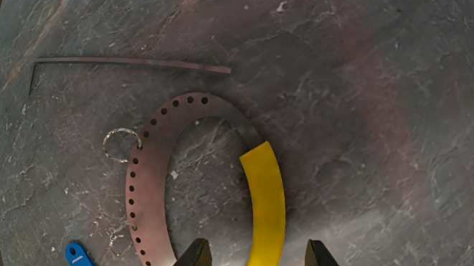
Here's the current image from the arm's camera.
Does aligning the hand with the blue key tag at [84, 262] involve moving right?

no

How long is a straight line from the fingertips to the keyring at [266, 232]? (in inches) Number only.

1.3

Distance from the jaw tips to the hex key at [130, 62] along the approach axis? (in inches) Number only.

2.8

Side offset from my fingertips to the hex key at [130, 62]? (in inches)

left 2.9

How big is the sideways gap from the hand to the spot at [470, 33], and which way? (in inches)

right 6.0

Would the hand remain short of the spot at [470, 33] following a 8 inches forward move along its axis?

no

